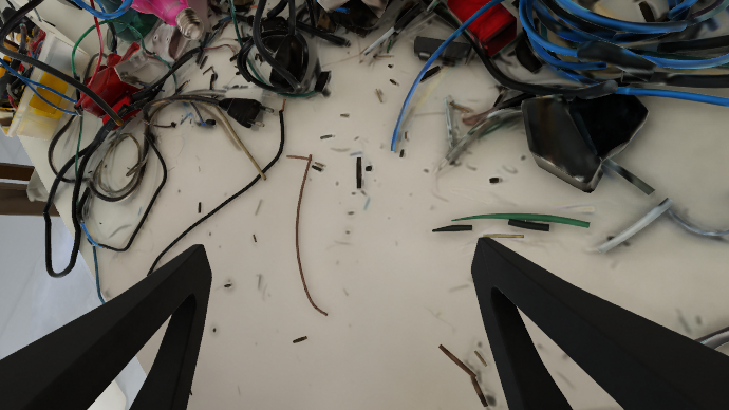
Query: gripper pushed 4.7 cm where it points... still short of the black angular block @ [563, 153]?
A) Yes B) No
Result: A) Yes
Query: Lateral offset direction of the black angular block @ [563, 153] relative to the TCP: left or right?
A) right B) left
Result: A) right
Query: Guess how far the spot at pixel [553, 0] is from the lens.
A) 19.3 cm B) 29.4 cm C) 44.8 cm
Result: A) 19.3 cm
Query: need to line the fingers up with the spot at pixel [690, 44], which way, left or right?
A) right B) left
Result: A) right
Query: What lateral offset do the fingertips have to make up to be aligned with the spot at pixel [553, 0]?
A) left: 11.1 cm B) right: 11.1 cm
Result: B) right: 11.1 cm
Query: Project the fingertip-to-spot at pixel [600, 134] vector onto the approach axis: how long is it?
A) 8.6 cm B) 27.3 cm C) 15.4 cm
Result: A) 8.6 cm
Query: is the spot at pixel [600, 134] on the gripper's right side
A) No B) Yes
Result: B) Yes
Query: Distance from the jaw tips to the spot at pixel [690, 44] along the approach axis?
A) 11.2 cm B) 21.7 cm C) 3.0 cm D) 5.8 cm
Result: A) 11.2 cm
